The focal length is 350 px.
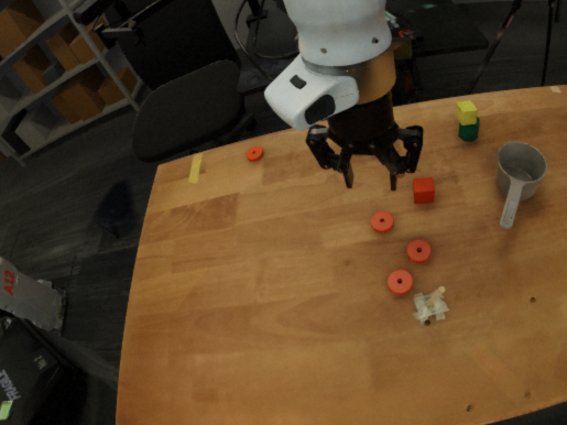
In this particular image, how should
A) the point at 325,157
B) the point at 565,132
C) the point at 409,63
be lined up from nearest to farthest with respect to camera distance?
the point at 325,157 < the point at 565,132 < the point at 409,63

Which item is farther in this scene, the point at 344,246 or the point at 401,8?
the point at 401,8

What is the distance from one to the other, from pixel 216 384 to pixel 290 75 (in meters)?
0.43

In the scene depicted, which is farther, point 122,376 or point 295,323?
point 122,376

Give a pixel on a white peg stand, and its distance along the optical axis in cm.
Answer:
(424, 311), 44.1 cm

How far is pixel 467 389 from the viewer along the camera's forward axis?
0.36 metres

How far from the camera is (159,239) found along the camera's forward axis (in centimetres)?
67.7

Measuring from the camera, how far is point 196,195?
71.2cm

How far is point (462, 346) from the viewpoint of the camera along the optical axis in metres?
0.40

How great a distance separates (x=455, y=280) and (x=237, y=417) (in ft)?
1.21

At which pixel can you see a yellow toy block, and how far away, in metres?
(468, 109), 0.526 metres

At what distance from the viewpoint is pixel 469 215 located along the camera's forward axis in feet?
1.64

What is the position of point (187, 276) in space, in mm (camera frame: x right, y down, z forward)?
(-171, 113, 603)

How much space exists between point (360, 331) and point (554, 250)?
32.4cm

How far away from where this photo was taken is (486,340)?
39.1 centimetres

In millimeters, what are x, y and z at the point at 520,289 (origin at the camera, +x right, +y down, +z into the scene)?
(333, 106, 410)

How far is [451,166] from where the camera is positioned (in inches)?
22.00

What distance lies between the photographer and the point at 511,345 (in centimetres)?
37.4

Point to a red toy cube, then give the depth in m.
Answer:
[424,188], 0.514 m

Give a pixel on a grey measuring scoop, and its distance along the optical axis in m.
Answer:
(520,176), 0.501 m

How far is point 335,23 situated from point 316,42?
1.16 inches

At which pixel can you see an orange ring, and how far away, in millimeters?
(403, 274), 473 millimeters
